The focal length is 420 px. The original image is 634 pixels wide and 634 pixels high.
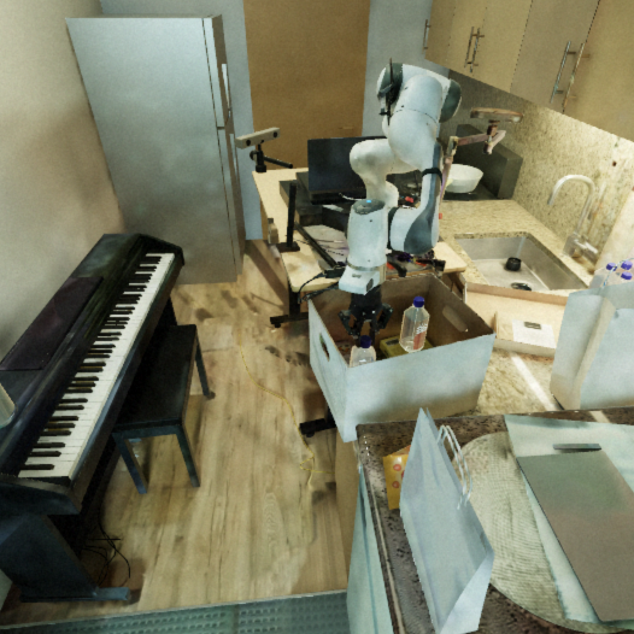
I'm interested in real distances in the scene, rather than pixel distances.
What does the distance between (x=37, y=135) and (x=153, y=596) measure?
199.7cm

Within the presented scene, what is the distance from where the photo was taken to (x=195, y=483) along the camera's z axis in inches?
74.29

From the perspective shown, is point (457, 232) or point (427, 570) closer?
point (427, 570)

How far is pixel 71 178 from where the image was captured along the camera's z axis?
7.292 ft

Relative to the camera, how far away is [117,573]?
1.63m

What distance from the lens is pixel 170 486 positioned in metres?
1.91

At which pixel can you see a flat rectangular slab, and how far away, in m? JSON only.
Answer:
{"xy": [597, 553], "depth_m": 0.743}

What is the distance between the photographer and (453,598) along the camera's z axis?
1.891ft

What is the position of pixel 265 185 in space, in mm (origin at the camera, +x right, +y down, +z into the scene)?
(-270, -700, 2242)

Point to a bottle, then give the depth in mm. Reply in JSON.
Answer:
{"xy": [408, 342], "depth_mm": 1275}

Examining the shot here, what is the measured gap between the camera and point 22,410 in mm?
1230

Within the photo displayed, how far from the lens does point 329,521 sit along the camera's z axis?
1783 millimetres

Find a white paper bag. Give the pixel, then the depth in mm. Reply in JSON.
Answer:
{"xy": [617, 344], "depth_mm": 964}

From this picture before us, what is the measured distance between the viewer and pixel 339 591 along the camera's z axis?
1.57 metres

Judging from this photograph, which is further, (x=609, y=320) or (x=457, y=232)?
(x=457, y=232)

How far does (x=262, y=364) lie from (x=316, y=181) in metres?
1.18

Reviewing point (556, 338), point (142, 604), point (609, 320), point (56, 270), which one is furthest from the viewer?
point (56, 270)

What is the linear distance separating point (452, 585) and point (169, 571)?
142.7cm

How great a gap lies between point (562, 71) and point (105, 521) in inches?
97.96

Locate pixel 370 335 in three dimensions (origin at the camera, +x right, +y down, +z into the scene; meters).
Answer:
(0.135, 0.046, 1.061)
